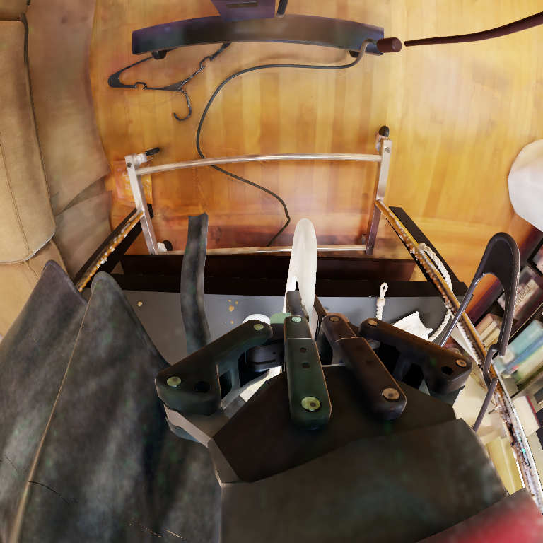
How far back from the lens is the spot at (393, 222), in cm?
59.5 centimetres

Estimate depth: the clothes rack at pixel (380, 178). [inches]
25.9 inches

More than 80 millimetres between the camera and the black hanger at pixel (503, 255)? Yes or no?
yes

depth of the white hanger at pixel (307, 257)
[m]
0.141 metres

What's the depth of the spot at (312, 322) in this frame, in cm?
14.5 centimetres

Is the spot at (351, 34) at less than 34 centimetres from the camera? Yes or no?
no

